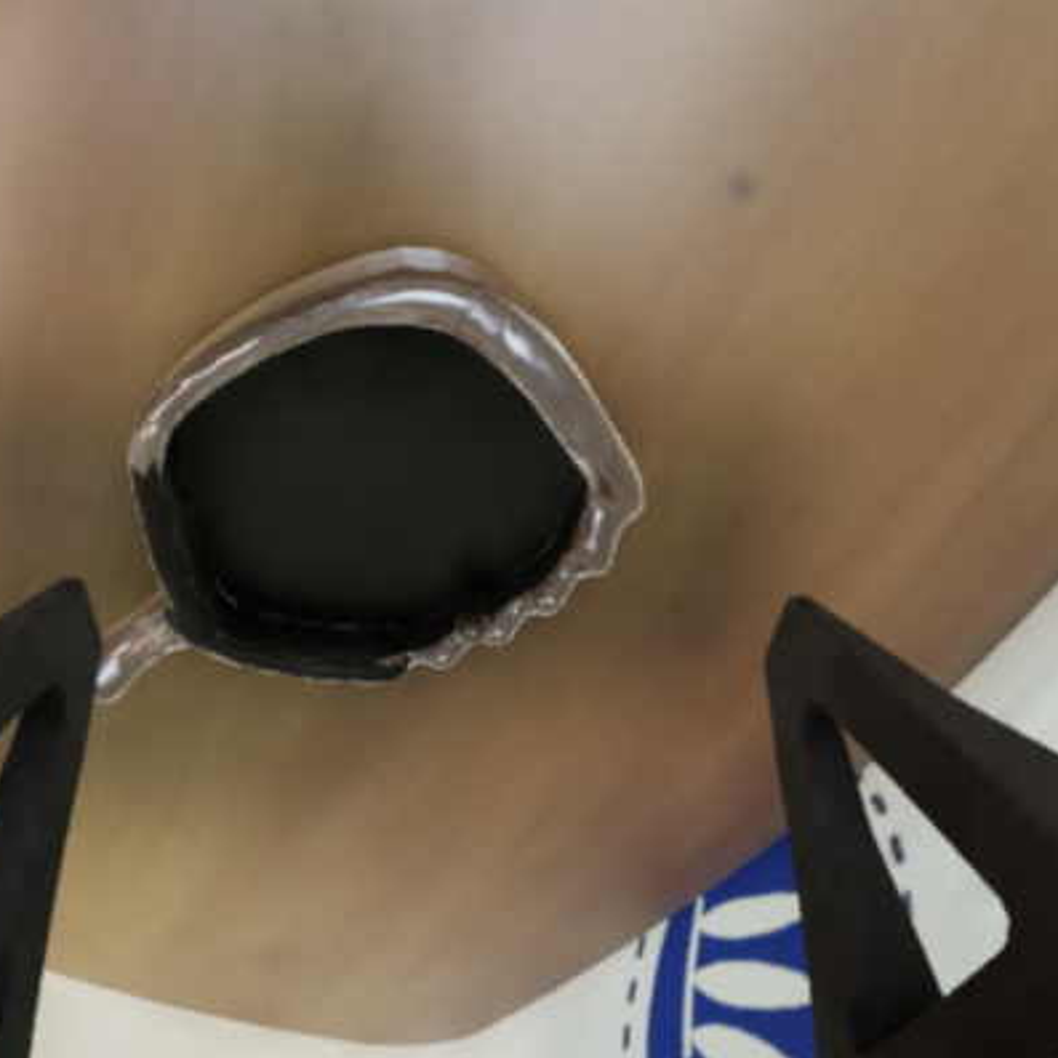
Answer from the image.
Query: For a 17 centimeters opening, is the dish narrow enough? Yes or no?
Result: Yes.
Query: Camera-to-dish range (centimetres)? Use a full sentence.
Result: The dish has a depth from the camera of 12.7 centimeters.
